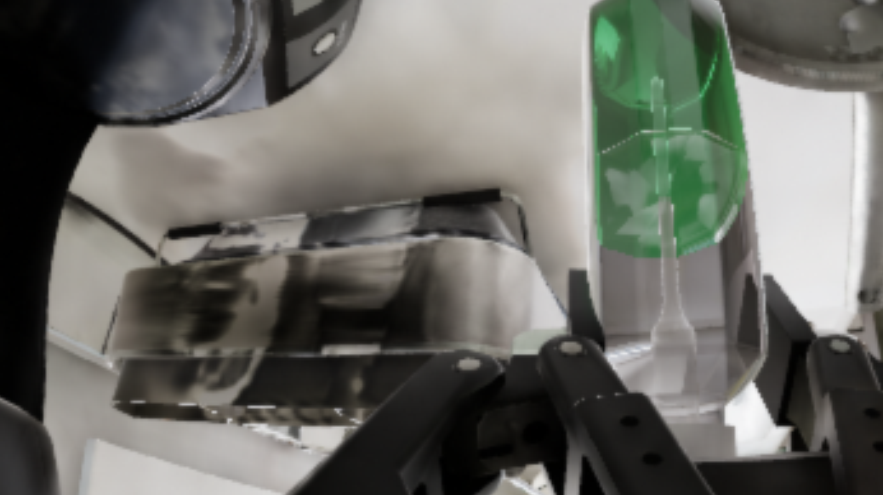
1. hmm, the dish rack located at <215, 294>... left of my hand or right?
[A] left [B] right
A
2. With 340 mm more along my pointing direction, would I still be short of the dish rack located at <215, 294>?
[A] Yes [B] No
B
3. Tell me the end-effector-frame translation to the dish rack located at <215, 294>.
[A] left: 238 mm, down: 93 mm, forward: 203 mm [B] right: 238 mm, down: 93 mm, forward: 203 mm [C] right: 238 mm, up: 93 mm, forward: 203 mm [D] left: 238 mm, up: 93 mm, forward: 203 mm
A
